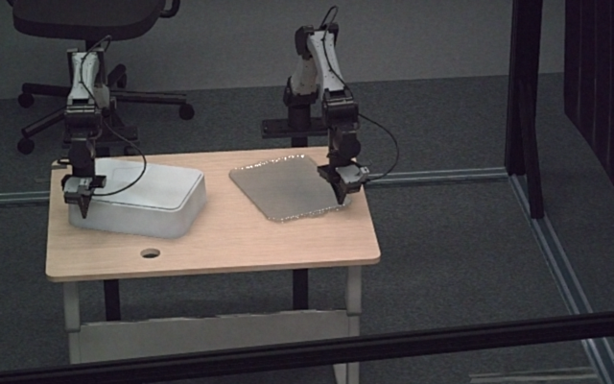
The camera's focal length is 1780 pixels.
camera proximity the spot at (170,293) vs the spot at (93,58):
the spot at (93,58)
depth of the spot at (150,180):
446 centimetres
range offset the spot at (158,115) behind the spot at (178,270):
208 centimetres
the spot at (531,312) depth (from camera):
517 centimetres
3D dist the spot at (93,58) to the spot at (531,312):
156 centimetres
